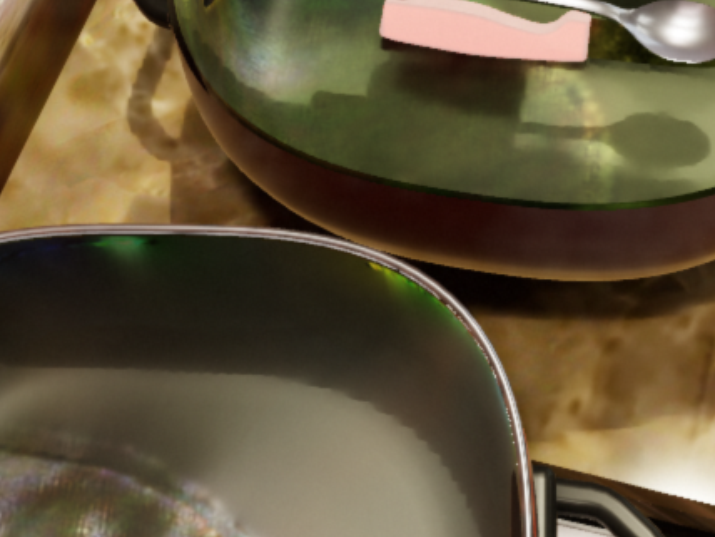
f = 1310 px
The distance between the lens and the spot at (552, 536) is 0.481 meters.
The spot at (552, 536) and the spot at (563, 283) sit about 0.185 meters from each other.
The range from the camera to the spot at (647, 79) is 0.619 meters.
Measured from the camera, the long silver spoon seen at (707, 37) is 0.555 meters away.
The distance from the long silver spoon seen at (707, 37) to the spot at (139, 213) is 0.303 meters.
